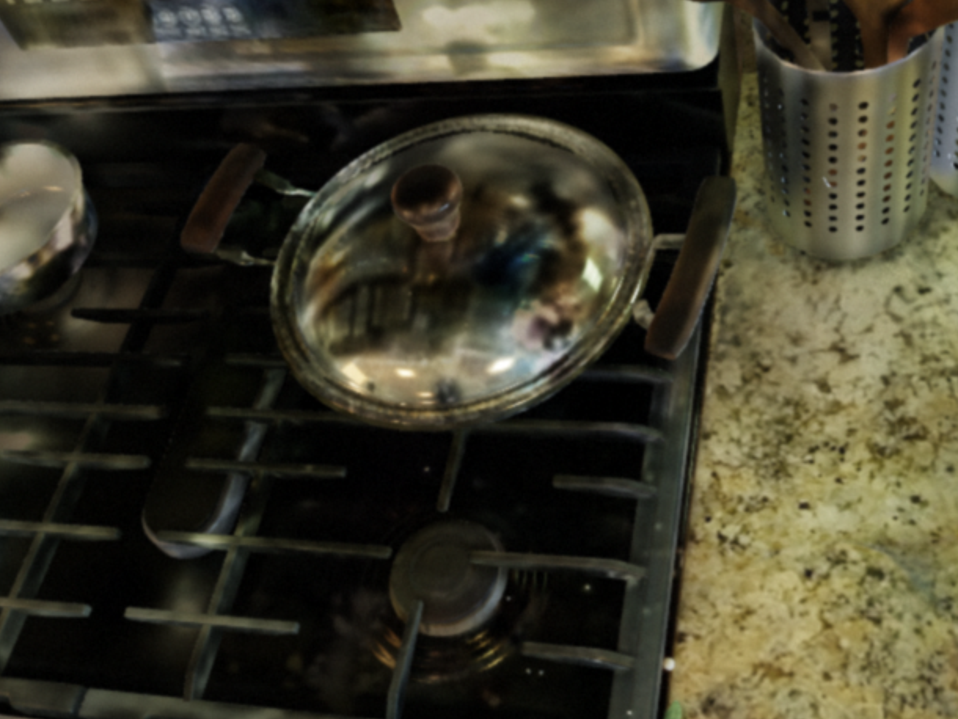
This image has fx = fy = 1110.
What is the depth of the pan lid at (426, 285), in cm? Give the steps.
True size ≈ 26.9 cm
Opposite edges: (286, 356), (634, 182)
Size in the image = √((634 - 286)² + (356 - 182)²) = 389 px
Depth = focal length × true size / size in the image = 1110 × 26.9 / 389 = 76.8 cm
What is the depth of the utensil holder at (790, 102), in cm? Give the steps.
True size ≈ 11.6 cm
Opposite edges: (760, 118), (936, 118)
Size in the image = 936 - 760 = 176 px
Depth = focal length × true size / size in the image = 1110 × 11.6 / 176 = 73.2 cm
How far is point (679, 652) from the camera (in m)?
0.685
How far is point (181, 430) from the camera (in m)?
0.853
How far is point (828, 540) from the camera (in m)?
0.706
